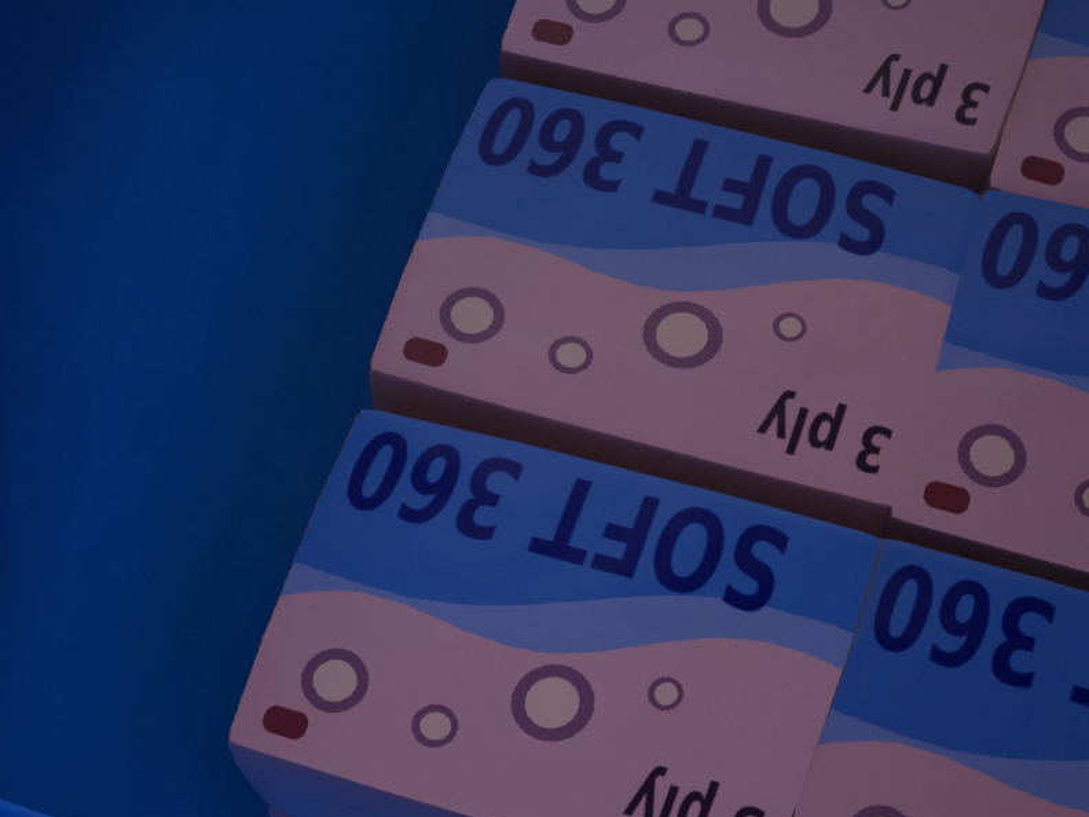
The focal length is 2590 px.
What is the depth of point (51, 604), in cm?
55.4
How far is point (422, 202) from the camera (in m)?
0.708
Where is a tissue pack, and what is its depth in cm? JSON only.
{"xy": [601, 656], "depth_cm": 57.2}
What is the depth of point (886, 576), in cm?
57.3
